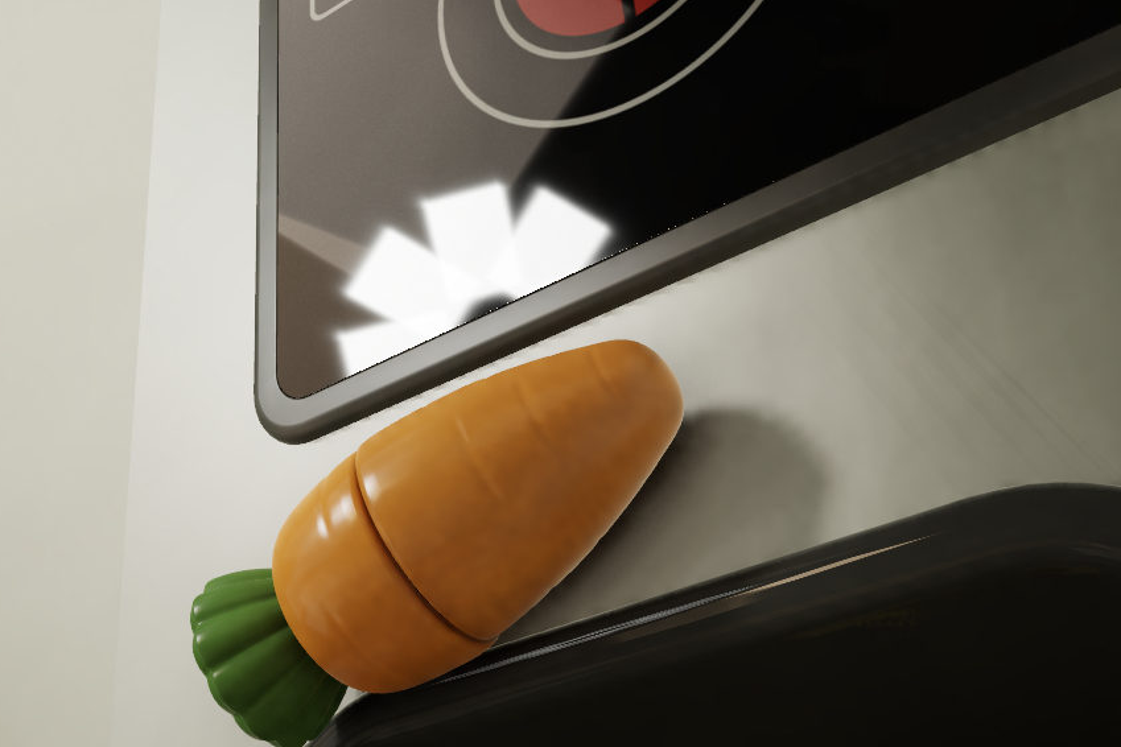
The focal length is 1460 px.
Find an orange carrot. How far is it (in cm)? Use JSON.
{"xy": [483, 455], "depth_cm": 21.7}
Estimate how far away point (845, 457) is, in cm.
21.5
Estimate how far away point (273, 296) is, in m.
0.313
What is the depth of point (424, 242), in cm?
28.9
